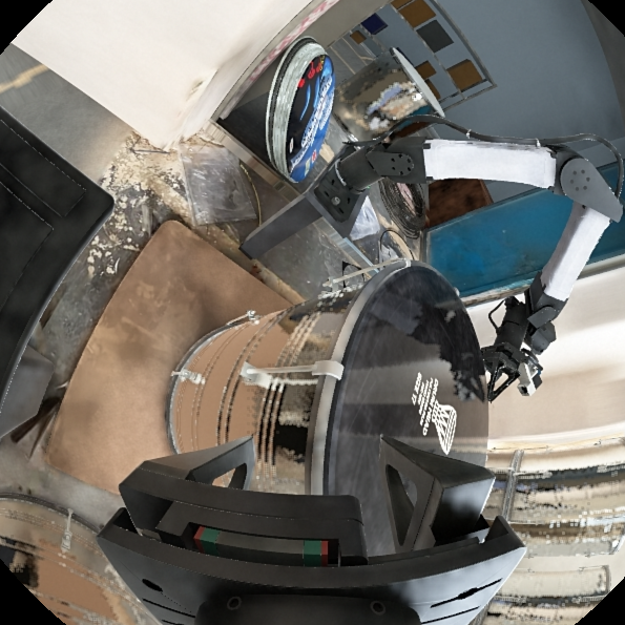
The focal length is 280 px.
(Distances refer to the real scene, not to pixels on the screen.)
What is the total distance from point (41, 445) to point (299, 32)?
1022mm

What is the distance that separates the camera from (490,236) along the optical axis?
111.1 cm

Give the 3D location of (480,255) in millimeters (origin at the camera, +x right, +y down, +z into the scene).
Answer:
(769, -258, 1107)

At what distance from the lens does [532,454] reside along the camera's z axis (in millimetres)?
708

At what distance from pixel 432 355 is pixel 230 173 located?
0.695 m

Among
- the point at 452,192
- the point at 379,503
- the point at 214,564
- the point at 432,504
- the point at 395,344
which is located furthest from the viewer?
the point at 452,192

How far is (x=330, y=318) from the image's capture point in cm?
25.1

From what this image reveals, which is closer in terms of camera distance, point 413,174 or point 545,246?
point 413,174

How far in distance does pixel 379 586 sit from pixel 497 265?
127.7cm

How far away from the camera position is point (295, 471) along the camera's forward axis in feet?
0.604

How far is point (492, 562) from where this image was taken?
3.3cm

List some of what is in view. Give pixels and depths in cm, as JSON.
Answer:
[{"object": "drum", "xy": [543, 513], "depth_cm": 48.9}, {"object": "brown board", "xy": [149, 319], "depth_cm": 49.4}, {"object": "plastic bag", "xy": [217, 202], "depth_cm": 65.1}]

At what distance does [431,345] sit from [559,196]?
130.4 centimetres

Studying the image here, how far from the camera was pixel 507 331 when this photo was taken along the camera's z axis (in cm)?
44.3

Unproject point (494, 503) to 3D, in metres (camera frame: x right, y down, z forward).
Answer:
(0.588, 0.633, 0.631)

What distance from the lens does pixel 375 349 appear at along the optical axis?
0.709ft

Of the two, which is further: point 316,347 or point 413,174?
point 413,174

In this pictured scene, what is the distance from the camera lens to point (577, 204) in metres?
0.269
